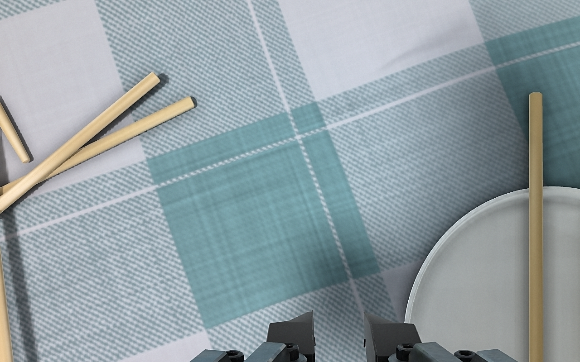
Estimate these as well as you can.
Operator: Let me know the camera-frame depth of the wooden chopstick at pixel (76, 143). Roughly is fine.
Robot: 27 centimetres
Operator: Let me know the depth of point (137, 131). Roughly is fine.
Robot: 27 centimetres
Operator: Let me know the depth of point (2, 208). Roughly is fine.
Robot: 26 centimetres
